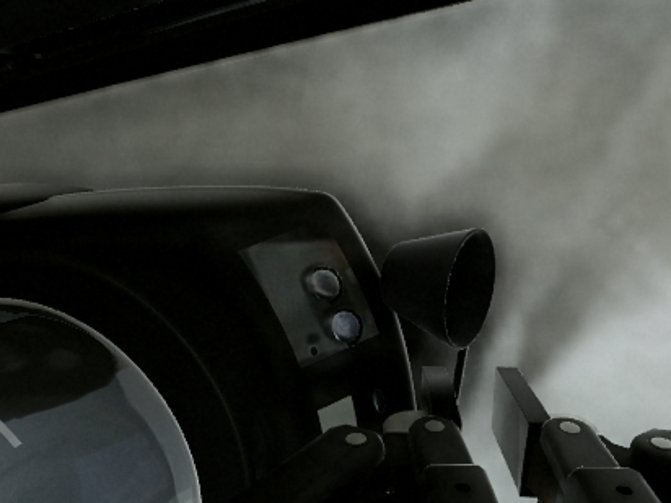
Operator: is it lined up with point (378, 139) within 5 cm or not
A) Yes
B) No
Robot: B)
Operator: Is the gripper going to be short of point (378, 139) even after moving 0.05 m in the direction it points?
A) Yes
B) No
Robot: B)
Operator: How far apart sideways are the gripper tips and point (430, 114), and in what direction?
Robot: left: 1.2 cm
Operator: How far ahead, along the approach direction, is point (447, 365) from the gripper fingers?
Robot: 1.5 cm
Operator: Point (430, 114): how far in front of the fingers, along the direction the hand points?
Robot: 1.8 cm
